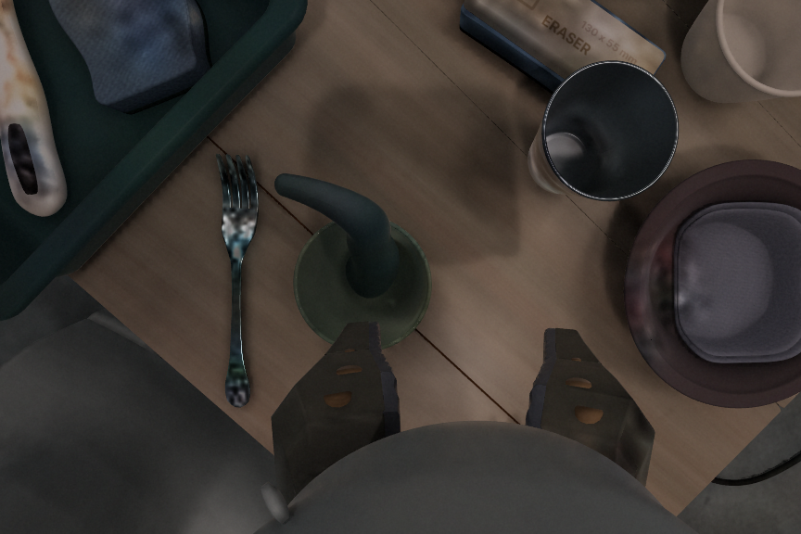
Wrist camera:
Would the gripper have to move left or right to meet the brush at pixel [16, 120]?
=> left
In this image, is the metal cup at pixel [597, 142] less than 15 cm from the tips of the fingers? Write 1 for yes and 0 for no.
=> 0
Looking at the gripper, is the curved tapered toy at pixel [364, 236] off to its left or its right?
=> left
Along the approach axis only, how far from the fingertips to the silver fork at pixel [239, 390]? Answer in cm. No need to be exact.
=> 13 cm
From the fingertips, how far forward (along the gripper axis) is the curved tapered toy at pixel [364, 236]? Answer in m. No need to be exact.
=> 0.04 m
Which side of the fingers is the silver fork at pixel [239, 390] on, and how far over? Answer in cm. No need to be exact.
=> left by 16 cm
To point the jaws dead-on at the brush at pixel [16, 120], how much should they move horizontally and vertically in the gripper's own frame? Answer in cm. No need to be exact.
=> left by 29 cm; up by 10 cm
